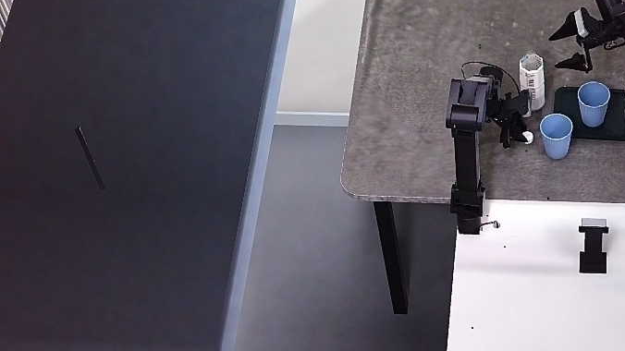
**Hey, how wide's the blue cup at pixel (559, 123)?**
7 centimetres.

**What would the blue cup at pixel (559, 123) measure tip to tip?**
12 centimetres.

